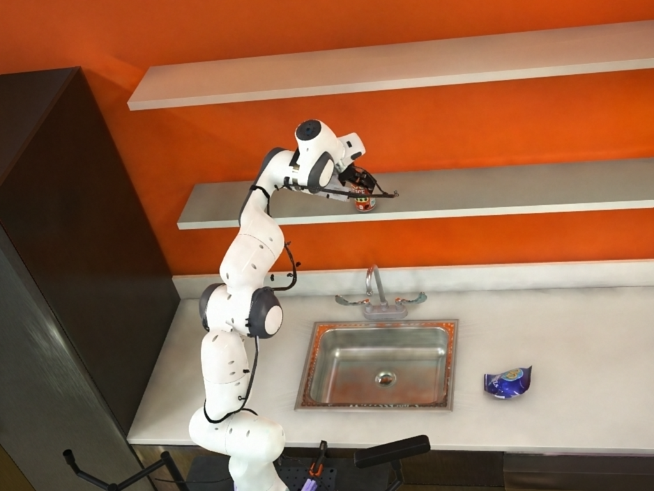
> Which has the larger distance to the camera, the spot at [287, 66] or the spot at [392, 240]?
Comparing how far the spot at [287, 66] and the spot at [392, 240] are from the camera, the farther is the spot at [392, 240].
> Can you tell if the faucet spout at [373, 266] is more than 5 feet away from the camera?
yes
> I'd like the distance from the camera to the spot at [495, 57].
Relative to the camera, the spot at [495, 57] sits at a depth of 7 feet.
